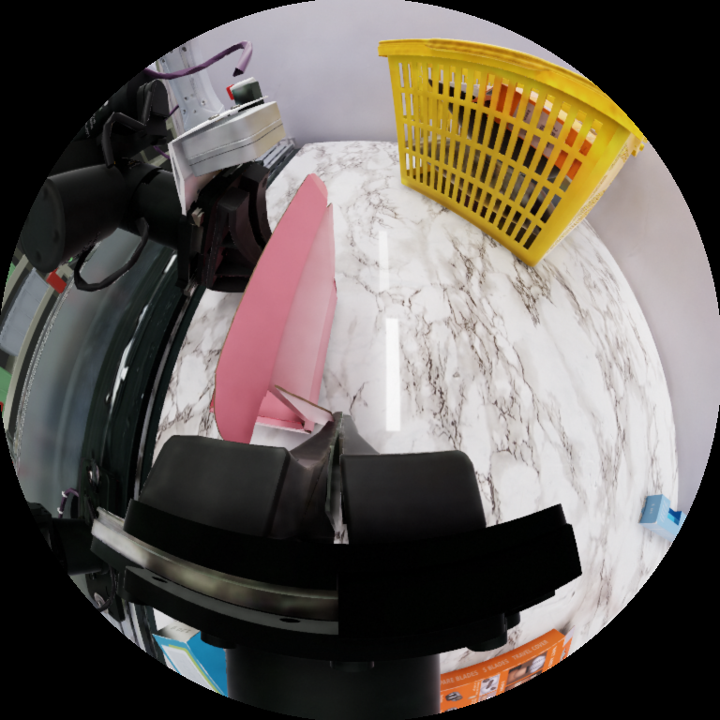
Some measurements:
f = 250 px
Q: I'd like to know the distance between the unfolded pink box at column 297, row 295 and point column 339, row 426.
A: Approx. 0.064 m
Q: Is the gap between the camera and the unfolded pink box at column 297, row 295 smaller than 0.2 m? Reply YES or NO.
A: YES
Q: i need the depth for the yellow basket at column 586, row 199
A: Approx. 0.133 m
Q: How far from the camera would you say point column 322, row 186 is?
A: Approx. 0.133 m
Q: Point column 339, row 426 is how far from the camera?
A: Approx. 0.114 m
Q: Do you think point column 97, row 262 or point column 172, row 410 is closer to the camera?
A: Point column 172, row 410
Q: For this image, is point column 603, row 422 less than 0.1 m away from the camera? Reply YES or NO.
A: NO
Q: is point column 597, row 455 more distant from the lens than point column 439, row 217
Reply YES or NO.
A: NO
